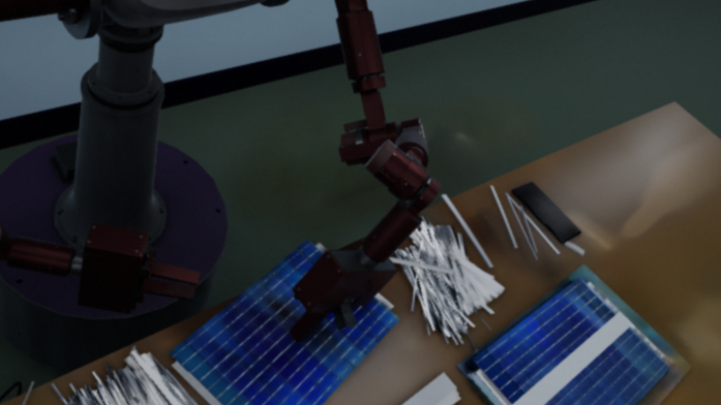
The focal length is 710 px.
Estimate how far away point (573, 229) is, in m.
1.447
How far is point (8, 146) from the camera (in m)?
2.112
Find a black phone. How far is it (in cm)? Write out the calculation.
Location: (538, 207)
Edges: (519, 186), (571, 238)
Size in pixels = √((571 − 519)² + (238 − 186)²) = 74 px
Actual size ≈ 15.0 cm
Distance = focal length × actual size / size in pixels = 710 × 15.0 / 74 = 143.9 cm
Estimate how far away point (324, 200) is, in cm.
232.4
